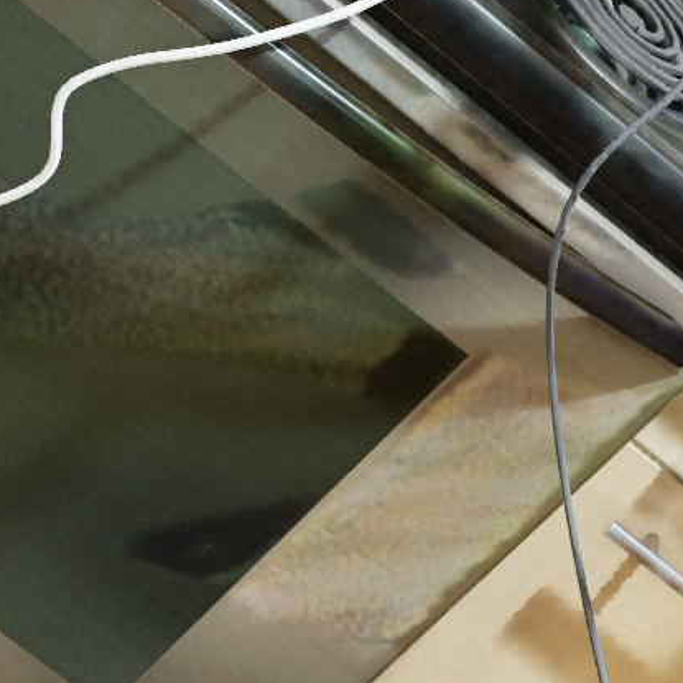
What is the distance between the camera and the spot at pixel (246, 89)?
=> 2.34 m
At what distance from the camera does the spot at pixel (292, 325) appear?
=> 2.41 m
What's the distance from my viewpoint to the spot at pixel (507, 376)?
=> 2.42 m
